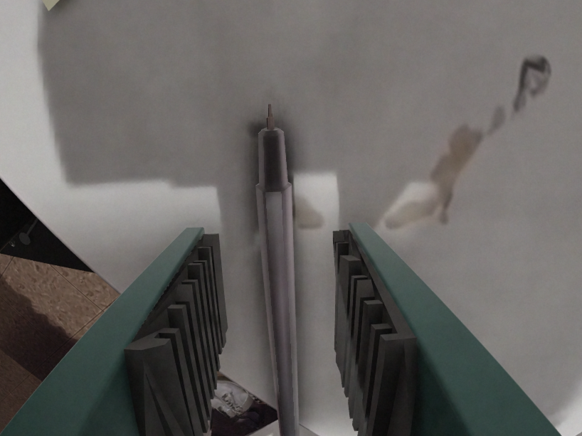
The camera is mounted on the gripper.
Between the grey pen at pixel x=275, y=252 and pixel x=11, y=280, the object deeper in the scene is pixel x=11, y=280.
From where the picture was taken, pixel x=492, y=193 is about 4 inches away.
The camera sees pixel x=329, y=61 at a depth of 3 inches.
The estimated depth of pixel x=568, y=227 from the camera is 4 inches.
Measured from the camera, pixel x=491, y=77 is 3 inches away.
